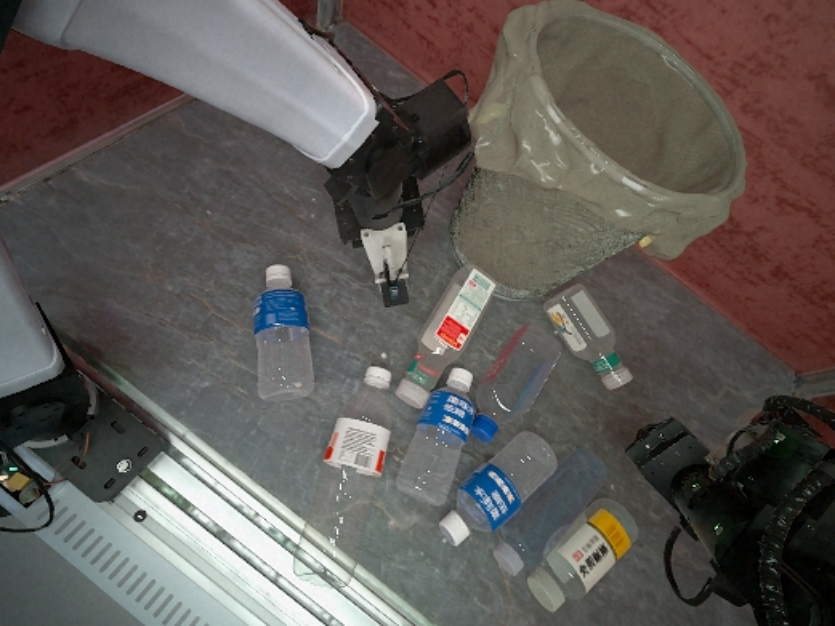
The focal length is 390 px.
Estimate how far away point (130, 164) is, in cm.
52.0
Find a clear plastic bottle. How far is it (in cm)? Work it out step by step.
Location: (571, 322)
Edges: (560, 293), (615, 375)
Span in pixels = √((615 - 560)² + (375 - 293)²) = 99 px
Real span ≈ 14.4 cm
Distance from the camera = focal length × real span / span in pixels = 390 × 14.4 / 99 = 56.7 cm
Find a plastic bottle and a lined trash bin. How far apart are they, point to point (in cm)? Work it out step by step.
Plastic bottle: pixel (580, 567), depth ≈ 43.4 cm
Lined trash bin: pixel (630, 71), depth ≈ 48.9 cm
Offset in the image plane ≈ 59.7 cm
Depth offset = 48.9 - 43.4 = 5.5 cm
Distance = √(offset in the image plane² + depth offset²) = √(59.7² + 5.5²) = 60.0 cm
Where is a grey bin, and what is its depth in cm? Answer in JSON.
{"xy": [630, 237], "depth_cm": 43.4}
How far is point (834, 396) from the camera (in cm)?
72.7
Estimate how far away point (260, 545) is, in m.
0.405
